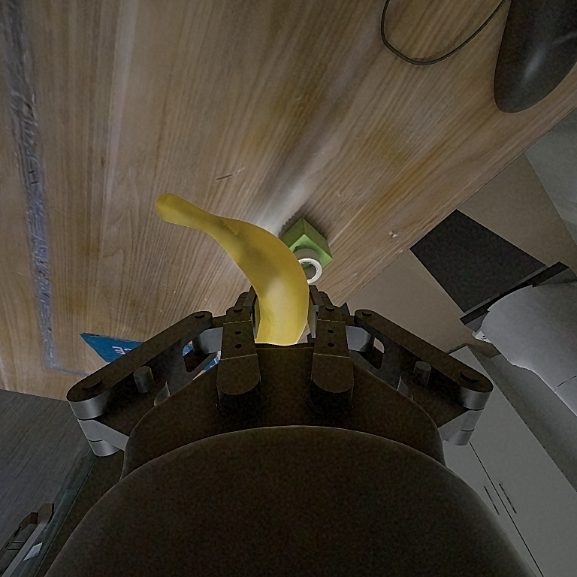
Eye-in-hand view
Point (x=31, y=138) is at a depth of 0.24m.
Seen from the camera, the yellow banana at (x=286, y=294) lies at a depth of 0.12m.
Relative to the camera, the green block at (x=298, y=239) sits at a depth of 0.26m.
A string stretched from the green block at (x=298, y=239) to point (x=31, y=138) would measure 0.31m.
The straight-line distance between the yellow banana at (x=286, y=294) and point (x=415, y=233) is 0.28m.
By my estimate, point (x=20, y=17) is 0.18m from the camera.
